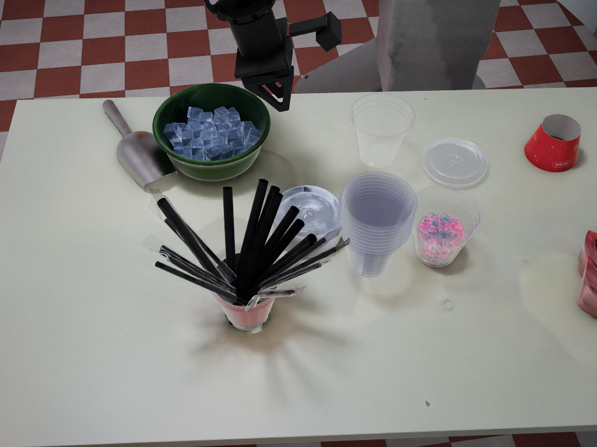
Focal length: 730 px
1. i need the depth for the clear plastic cup near (387, 139)
Report lengths in inches.
41.3
2. what depth is the red paper sleeve near (561, 159) at
Report lengths in inches.
43.5
3. I need to know: is the clear plastic lid near (457, 158) over 20 in from the camera?
Yes
